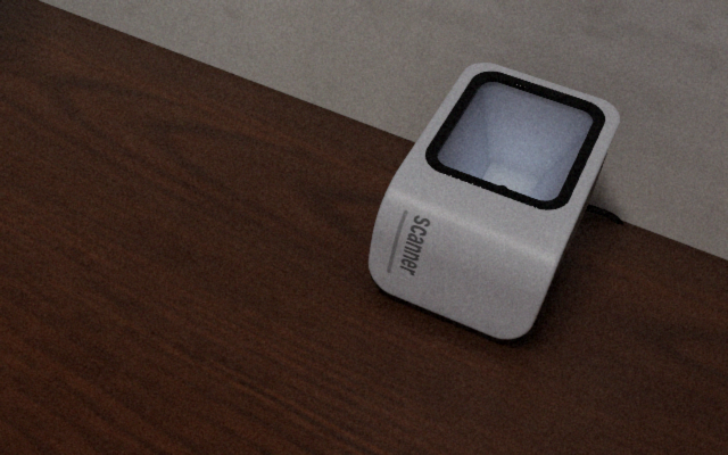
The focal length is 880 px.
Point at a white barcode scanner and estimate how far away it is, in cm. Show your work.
Position in the image: (469, 249)
Edge pixels: (405, 159), (576, 230)
Size in pixels = √((576 - 405)² + (230 - 159)²) = 185 px
Physical size ≈ 8.9 cm
Depth = focal length × physical size / size in pixels = 880 × 8.9 / 185 = 42.3 cm
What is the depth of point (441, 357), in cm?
41.2
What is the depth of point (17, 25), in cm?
64.7
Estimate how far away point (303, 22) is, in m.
0.599
